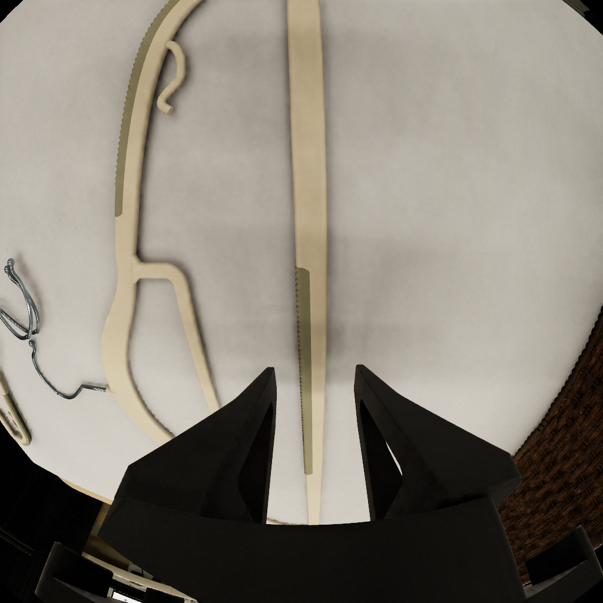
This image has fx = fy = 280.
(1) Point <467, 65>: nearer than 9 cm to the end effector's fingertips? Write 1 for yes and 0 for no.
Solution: 0
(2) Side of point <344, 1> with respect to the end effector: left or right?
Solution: Right.
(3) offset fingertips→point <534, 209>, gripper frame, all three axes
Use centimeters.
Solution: Right by 10.3 cm, up by 7.6 cm and forward by 1.6 cm.
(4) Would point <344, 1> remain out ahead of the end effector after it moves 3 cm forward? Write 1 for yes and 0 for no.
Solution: 0
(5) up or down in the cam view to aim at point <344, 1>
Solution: Up.
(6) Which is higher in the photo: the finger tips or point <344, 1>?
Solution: Point <344, 1>.
